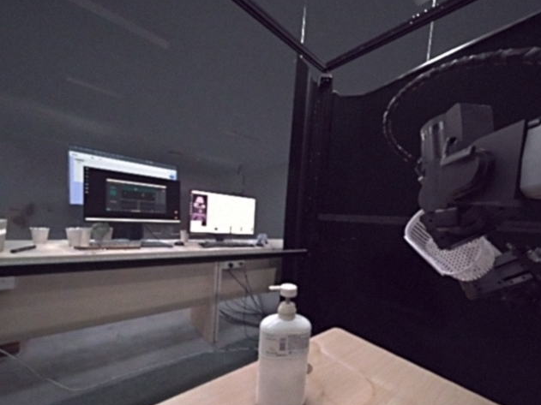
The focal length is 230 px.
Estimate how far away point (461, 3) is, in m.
1.057
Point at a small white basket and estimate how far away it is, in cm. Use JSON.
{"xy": [483, 247], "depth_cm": 36.1}
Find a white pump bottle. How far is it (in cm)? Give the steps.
Location: (282, 356)
Endpoints: (258, 361), (307, 364)
Size in pixels = sqrt((307 - 258)**2 + (364 - 361)**2) = 49 px
True size ~ 9.7 cm
Depth = focal length * true size / size in pixels = 230 * 9.7 / 49 = 45.5 cm
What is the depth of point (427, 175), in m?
0.273
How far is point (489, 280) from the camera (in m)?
0.485
